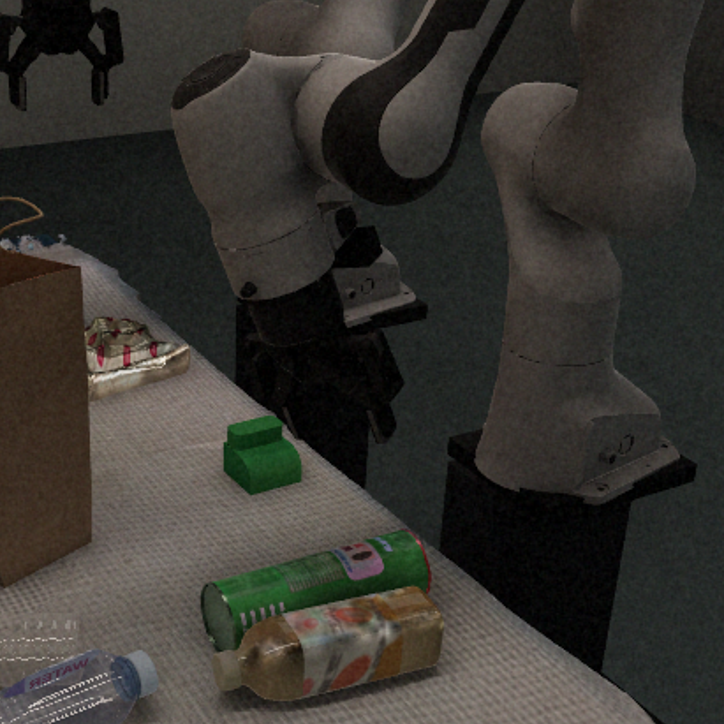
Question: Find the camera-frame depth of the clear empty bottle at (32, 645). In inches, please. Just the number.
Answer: 40.0

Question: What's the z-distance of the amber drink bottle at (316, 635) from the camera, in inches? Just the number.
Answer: 40.8

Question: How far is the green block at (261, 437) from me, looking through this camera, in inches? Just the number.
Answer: 53.7

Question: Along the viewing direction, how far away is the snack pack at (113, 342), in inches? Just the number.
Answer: 62.1

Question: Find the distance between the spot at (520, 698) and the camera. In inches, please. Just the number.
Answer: 42.1

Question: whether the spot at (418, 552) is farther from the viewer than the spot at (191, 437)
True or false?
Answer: false

